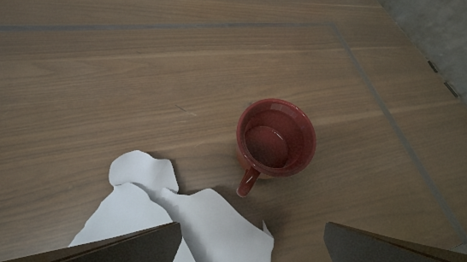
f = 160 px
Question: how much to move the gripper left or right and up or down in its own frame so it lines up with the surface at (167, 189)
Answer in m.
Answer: left by 0.102 m, then down by 0.058 m

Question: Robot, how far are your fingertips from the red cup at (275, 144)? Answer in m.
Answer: 0.176 m

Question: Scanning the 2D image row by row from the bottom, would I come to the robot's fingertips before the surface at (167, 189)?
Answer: yes

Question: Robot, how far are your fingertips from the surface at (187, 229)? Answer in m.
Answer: 0.140 m

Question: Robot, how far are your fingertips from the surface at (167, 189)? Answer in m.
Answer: 0.152 m

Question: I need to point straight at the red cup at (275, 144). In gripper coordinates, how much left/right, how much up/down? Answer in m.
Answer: right by 0.035 m, then down by 0.036 m

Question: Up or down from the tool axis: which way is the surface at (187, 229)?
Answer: down

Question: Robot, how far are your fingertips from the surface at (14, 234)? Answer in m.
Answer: 0.273 m

